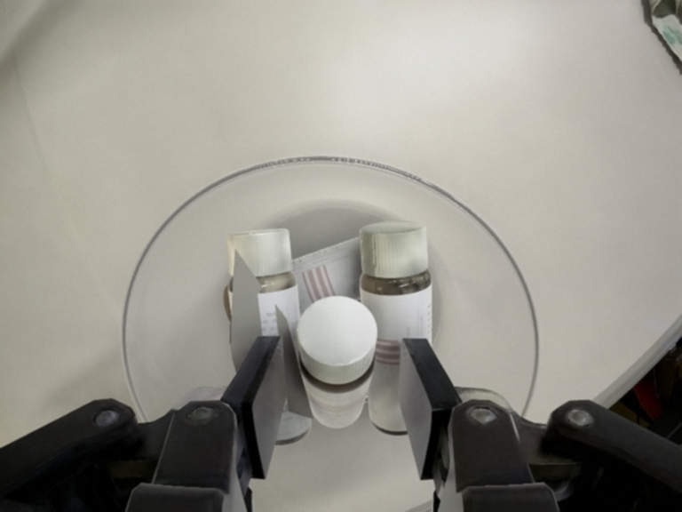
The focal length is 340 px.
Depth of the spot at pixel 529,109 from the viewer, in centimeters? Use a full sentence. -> The spot at pixel 529,109 is at a depth of 14.0 centimeters.
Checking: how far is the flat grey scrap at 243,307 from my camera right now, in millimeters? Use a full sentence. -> The range from the camera to the flat grey scrap at 243,307 is 102 millimeters.
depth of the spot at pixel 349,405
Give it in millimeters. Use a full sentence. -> In camera coordinates, the spot at pixel 349,405 has a depth of 108 millimeters.
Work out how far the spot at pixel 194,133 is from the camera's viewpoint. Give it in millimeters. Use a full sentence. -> The spot at pixel 194,133 appears at a camera distance of 143 millimeters.
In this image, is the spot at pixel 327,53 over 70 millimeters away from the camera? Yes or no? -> Yes.
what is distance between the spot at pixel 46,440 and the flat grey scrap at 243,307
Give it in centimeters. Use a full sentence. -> The straight-line distance between the spot at pixel 46,440 and the flat grey scrap at 243,307 is 7.0 centimeters.
